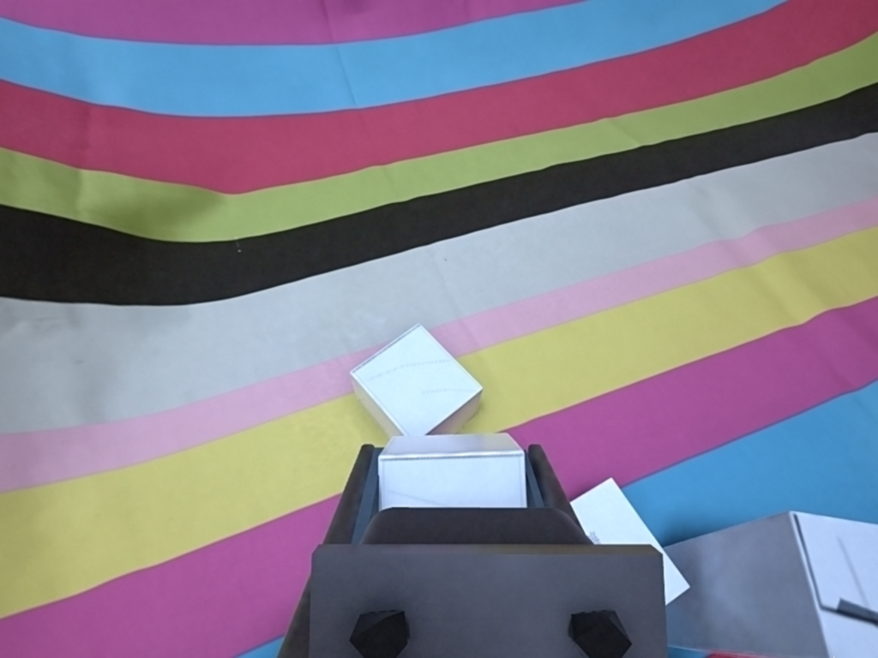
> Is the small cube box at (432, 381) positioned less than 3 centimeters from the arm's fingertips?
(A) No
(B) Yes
A
